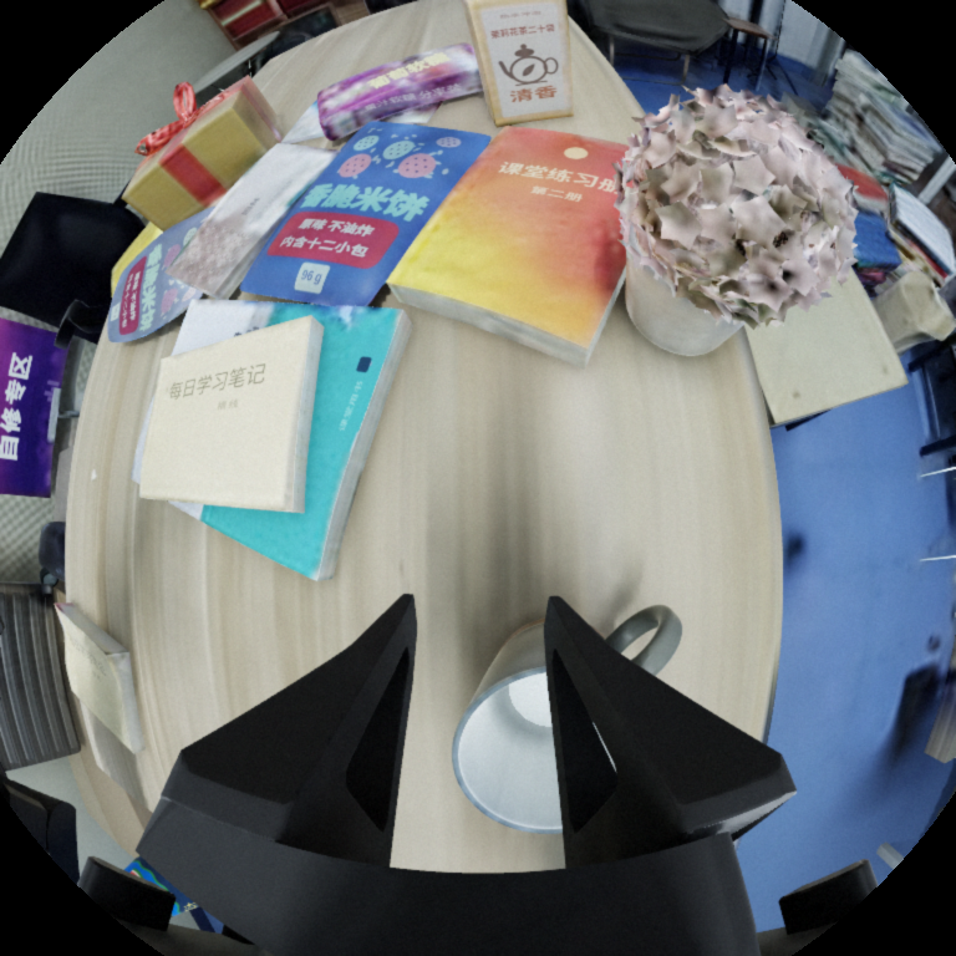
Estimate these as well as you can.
side shift to align with the teal book seen at (303, 547)	Left 116 millimeters.
the orange book seen at (522, 222) L/R of the gripper	Right.
claw tip to the spot at (657, 143) distance	183 millimeters.
the pink flowers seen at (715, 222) distance from fingertips	157 millimeters.
Camera frame vertical offset sign from the gripper's centerline for the orange book seen at (522, 222)	Up.
the teal book seen at (303, 547) ahead of fingertips along the gripper's axis	116 millimeters.
the spot at (529, 665) in-plane TCP correction	Right 18 millimeters; down 37 millimeters.
